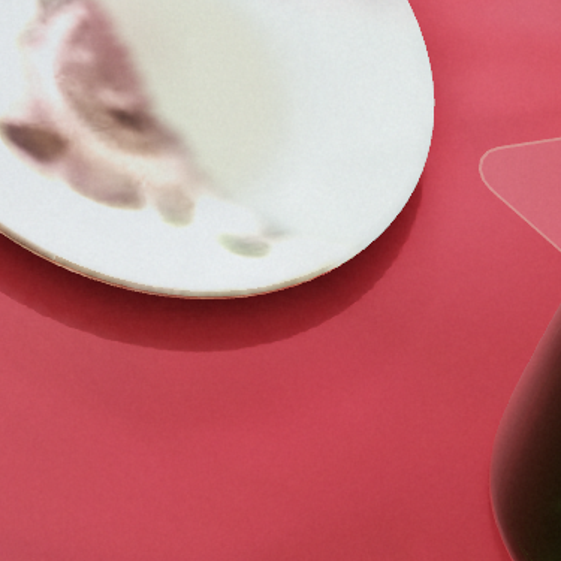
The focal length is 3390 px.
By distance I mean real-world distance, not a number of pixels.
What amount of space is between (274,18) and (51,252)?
0.095 metres

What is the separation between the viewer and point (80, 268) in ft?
2.274

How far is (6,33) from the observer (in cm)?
73.5

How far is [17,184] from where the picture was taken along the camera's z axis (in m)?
0.710

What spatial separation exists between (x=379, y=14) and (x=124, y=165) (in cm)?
7.2

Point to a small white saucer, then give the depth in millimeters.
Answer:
[93, 121], 729 millimeters

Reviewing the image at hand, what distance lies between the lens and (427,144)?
2.415 feet

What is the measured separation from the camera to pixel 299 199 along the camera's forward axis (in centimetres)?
72.9

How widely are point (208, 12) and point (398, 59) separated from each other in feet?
0.143

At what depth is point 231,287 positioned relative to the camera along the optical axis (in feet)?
2.299

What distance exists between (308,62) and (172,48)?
3.1 centimetres

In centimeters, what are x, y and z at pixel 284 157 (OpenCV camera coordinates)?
(0.1, -2.7, 73.8)

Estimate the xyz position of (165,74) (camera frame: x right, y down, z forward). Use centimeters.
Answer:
(-2.5, -4.5, 74.1)

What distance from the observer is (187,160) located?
0.730m

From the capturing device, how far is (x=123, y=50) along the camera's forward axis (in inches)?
29.20
